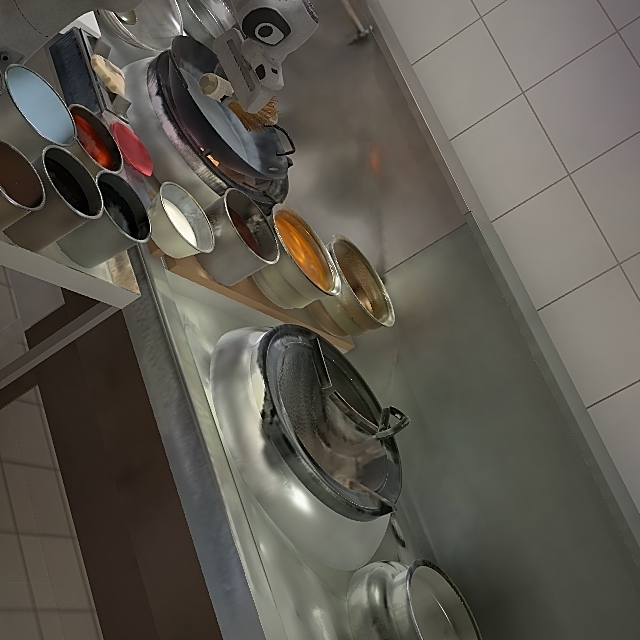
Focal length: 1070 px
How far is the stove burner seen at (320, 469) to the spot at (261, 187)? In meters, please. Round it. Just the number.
0.9
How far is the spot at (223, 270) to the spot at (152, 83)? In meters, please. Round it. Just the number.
0.6
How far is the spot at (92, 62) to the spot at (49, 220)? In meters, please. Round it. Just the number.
0.7
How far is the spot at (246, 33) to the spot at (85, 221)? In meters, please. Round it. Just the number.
0.6
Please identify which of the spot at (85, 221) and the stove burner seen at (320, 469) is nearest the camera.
spot at (85, 221)
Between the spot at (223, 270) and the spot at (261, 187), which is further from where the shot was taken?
spot at (261, 187)
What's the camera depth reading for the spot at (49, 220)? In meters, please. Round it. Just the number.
1.9
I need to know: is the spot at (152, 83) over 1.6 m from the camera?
Yes.
